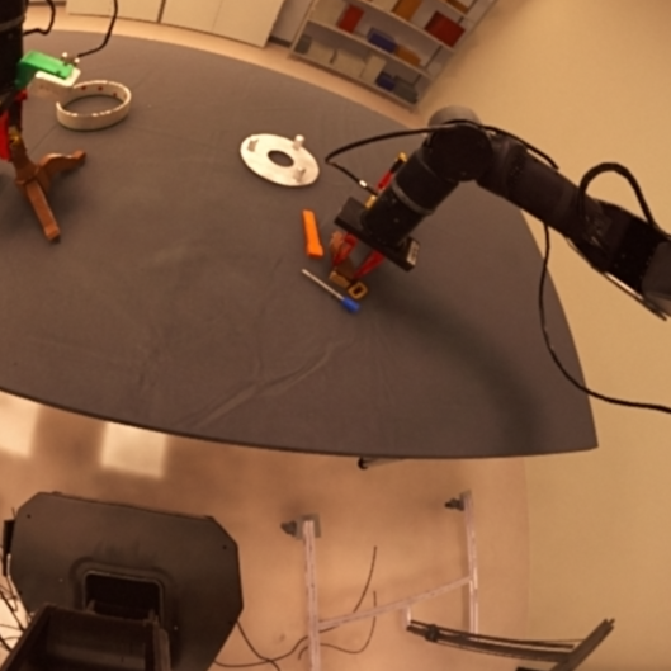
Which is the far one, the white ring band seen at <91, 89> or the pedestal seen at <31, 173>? white ring band
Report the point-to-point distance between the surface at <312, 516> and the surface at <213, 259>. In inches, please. 40.2
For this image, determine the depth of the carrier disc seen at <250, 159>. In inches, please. 19.5
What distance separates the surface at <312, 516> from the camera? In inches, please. 43.7
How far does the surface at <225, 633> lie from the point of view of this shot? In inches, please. 24.5
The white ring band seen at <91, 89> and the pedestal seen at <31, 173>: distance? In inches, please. 11.1
